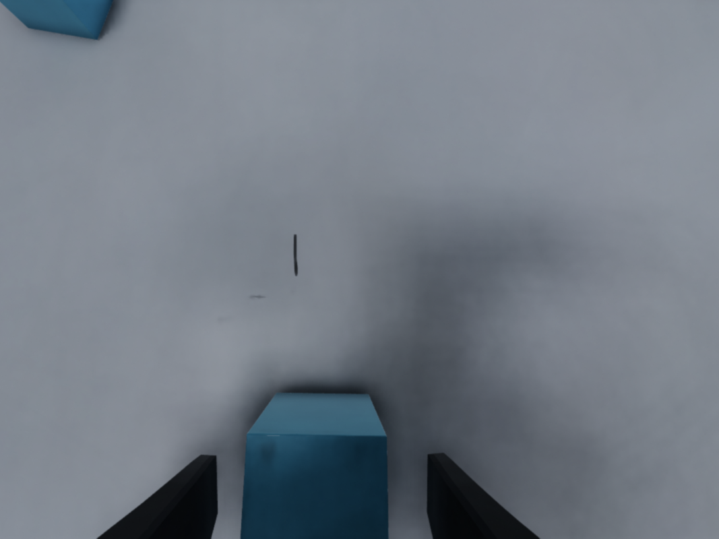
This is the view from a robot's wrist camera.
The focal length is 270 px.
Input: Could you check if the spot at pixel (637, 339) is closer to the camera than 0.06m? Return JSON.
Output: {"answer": false}
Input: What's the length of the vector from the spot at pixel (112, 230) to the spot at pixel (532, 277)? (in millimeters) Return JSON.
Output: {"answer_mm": 199}
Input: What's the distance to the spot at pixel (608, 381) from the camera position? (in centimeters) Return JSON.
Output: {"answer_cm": 13}
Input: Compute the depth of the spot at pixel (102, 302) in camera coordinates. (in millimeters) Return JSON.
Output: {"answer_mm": 109}
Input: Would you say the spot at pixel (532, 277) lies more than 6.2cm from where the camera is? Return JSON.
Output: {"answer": true}
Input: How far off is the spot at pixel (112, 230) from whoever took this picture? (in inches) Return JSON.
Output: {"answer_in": 4}
